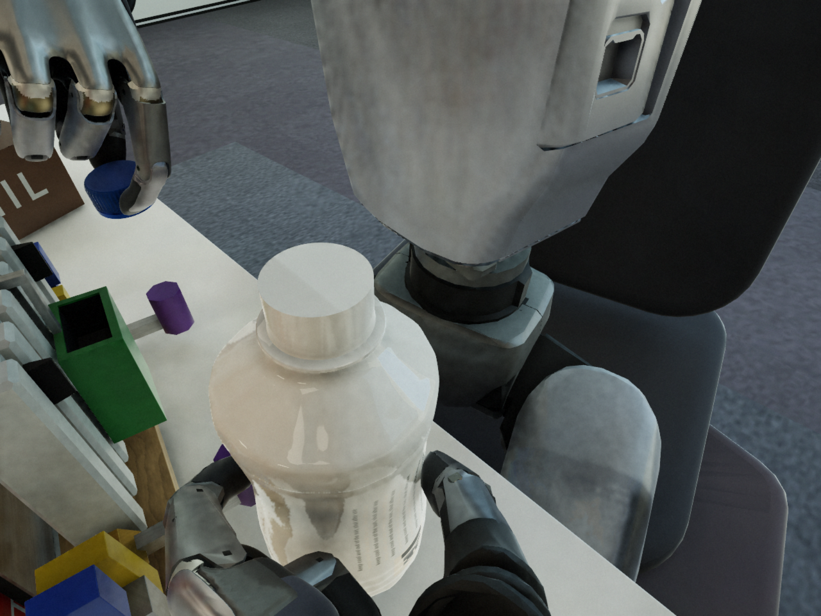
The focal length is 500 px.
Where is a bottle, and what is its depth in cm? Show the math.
Position in the image: (362, 364)
Endpoints: (209, 405), (430, 428)
Apparent size = √((430 − 209)² + (428 − 405)²) = 222 px
True size ≈ 5.7 cm
Depth = focal length × true size ÷ apparent size = 500 × 5.7 ÷ 222 = 12.8 cm
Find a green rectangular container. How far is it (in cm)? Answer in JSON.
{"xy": [101, 360], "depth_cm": 20.6}
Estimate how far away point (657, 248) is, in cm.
57.0
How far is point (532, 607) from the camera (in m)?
0.096
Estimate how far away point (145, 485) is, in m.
0.259
